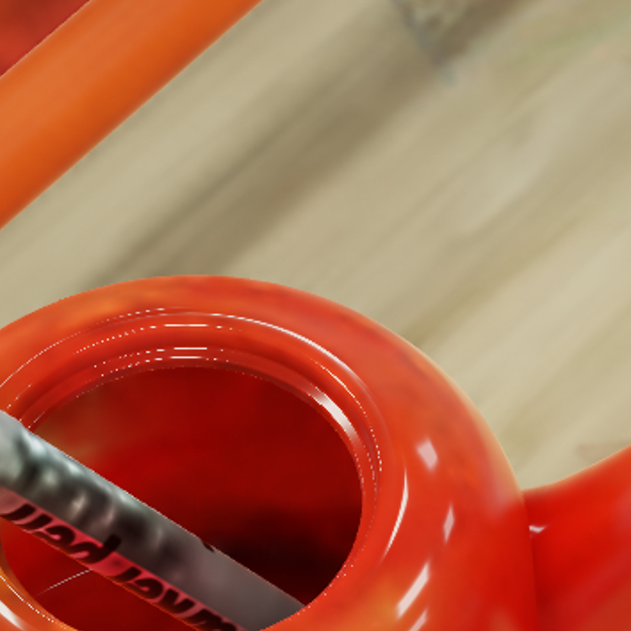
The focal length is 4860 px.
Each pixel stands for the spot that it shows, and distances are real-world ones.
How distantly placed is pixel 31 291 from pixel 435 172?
0.07 m

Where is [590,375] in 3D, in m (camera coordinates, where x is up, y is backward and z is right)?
(-0.010, -0.797, 0.045)

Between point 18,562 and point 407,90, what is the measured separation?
127 millimetres

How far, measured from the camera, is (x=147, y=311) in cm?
69.7

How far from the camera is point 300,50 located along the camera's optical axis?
2.770ft

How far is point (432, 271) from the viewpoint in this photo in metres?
0.81

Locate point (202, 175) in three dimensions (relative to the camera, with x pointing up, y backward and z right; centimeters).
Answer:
(2.4, -82.7, -1.9)

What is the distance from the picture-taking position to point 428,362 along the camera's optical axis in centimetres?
69.9

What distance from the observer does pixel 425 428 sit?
26.92 inches

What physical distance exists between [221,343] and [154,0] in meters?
0.09

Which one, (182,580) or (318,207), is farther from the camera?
(318,207)

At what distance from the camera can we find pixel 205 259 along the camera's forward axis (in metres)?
0.82

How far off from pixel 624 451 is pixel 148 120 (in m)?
0.17

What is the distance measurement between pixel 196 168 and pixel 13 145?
8.7cm

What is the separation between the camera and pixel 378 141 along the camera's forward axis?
2.724 ft

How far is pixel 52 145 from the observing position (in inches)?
29.48

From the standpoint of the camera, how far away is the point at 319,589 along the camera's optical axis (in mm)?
765

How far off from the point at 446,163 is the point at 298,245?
30 mm

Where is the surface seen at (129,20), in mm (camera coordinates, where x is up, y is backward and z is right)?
(46, -759, -29)
